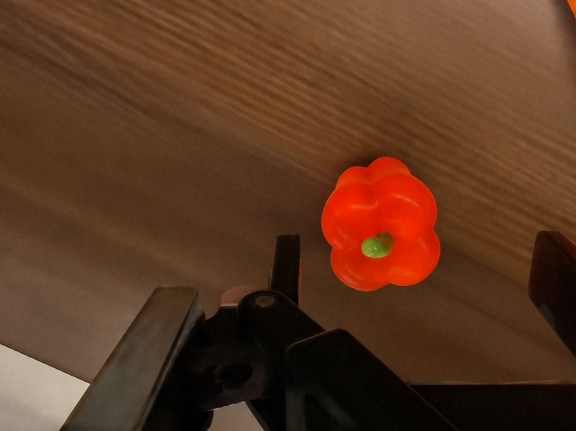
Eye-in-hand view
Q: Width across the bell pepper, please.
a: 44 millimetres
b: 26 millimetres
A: a
